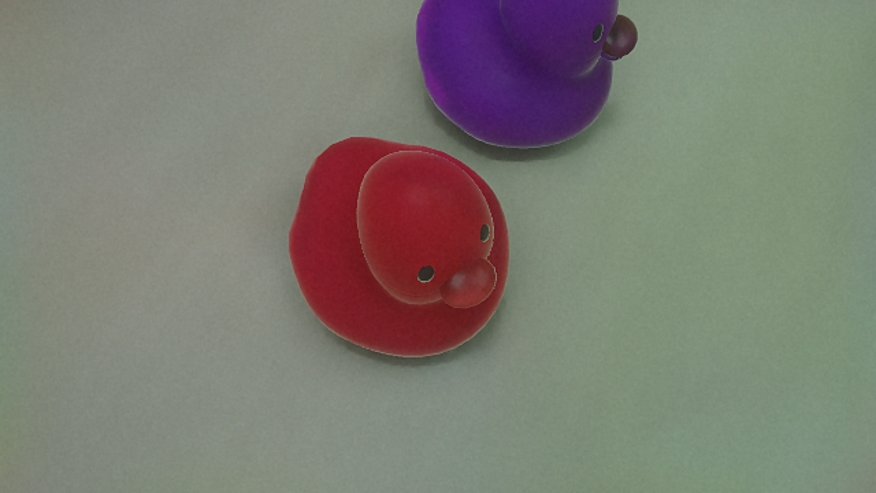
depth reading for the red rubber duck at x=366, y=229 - 14.8 cm.
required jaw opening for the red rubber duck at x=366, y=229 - 4.9 cm.
